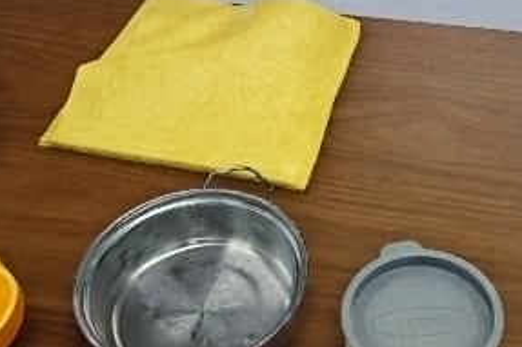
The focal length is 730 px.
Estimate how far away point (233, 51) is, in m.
0.44
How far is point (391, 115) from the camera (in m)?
0.42
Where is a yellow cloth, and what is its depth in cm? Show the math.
Position in the image: (224, 64)
Opposite edges: (100, 59), (334, 100)
Size in pixels = √((334 − 100)² + (100 − 59)²) = 238 px
True size ≈ 13.6 cm
Distance = focal length × true size / size in pixels = 730 × 13.6 / 238 = 41.7 cm
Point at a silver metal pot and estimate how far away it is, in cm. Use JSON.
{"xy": [240, 287], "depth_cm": 34.0}
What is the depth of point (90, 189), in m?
0.39
